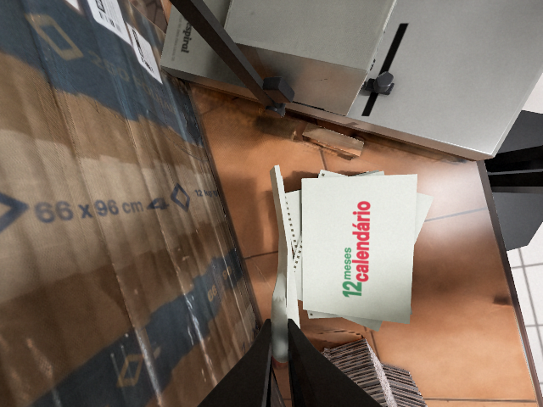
- Estimate the real-world distance between point [193, 138] and the thin calendar slab at pixel [278, 312]. In mm, please. Number only.
= 338
- Can you tell me which is farther away, point [193, 138] or the thin calendar slab at pixel [278, 312]?
= point [193, 138]
- Find the distance between point [482, 237] and the camera. In mm, please. Number only.
= 248
- Estimate how far from the lens point [338, 314] is. In mm, please. Number only.
= 247
